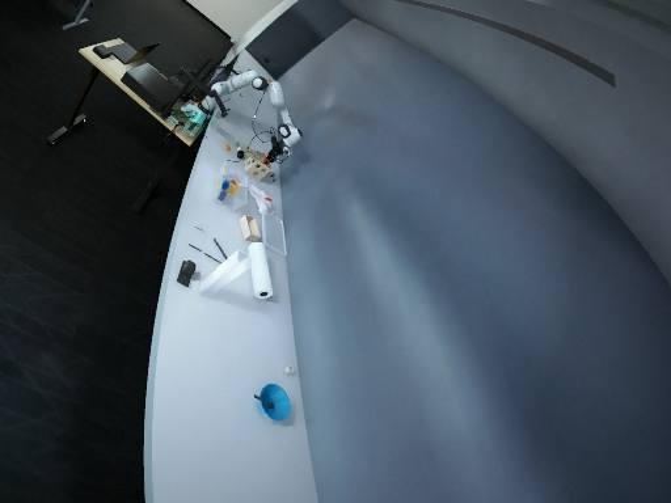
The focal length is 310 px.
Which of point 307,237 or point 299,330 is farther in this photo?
point 307,237

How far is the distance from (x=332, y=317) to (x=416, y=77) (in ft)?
6.015

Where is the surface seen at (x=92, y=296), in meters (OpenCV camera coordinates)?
(-1.701, 0.316, 1.704)

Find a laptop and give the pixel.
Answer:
(125, 51)

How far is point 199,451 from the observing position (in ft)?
2.857

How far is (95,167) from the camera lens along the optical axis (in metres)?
2.178

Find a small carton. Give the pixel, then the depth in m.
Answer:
(247, 228), 1.787 m

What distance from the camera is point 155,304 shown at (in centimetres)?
214.2

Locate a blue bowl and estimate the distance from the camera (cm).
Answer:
[279, 401], 128.2 cm

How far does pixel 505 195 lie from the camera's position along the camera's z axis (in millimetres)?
1220

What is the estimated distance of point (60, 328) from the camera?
4.577 ft

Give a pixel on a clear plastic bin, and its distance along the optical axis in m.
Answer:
(230, 203), 1.767 m

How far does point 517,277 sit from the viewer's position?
104.8 centimetres

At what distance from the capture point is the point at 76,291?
63.45 inches

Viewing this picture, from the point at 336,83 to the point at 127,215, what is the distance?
94.46 inches

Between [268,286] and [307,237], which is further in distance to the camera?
[307,237]

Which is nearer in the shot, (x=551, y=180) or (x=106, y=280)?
(x=551, y=180)

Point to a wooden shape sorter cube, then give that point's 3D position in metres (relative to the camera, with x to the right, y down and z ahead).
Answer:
(265,168), at (-0.522, -0.620, 2.227)

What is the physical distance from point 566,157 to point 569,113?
31.4 centimetres

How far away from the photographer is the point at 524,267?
1.040 m

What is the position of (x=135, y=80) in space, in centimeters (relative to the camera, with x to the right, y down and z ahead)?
(-141.2, -120.8, 165.4)

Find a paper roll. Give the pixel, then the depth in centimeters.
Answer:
(256,261), 164.7 centimeters

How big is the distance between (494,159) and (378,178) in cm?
70.7
